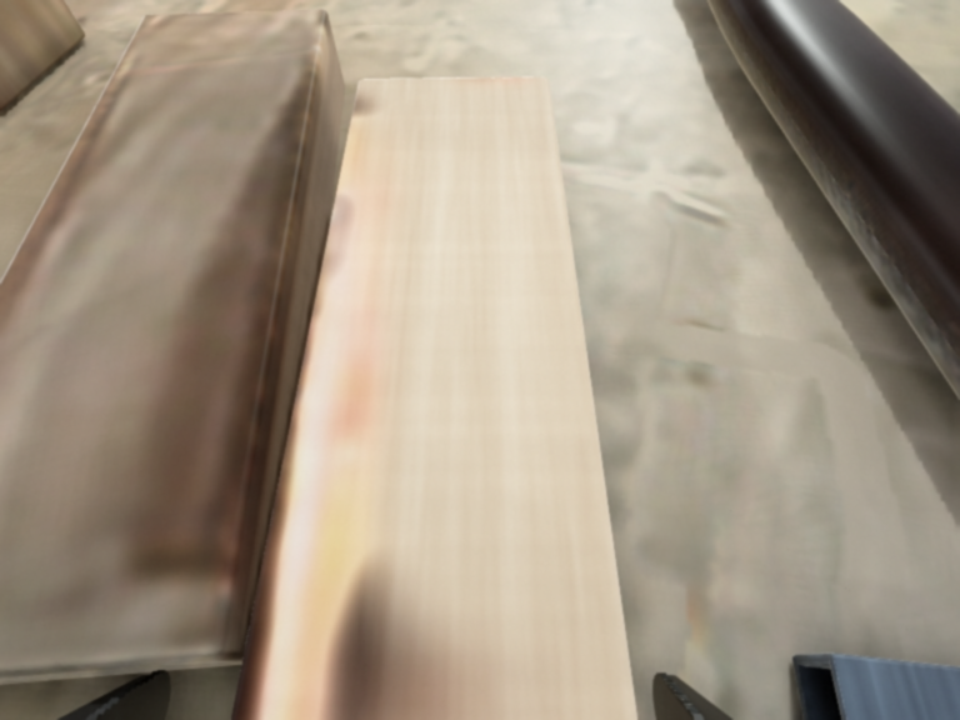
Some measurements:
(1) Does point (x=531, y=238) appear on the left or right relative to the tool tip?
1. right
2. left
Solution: 1. right
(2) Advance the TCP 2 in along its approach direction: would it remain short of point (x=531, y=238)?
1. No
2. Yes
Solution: 1. No
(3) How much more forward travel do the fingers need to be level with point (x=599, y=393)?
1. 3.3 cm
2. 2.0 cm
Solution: 1. 3.3 cm
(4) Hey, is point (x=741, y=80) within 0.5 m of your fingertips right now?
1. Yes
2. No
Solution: 1. Yes
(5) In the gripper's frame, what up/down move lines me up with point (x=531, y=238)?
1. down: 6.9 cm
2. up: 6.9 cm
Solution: 2. up: 6.9 cm
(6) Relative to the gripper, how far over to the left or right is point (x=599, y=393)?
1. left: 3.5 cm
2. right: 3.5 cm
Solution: 2. right: 3.5 cm
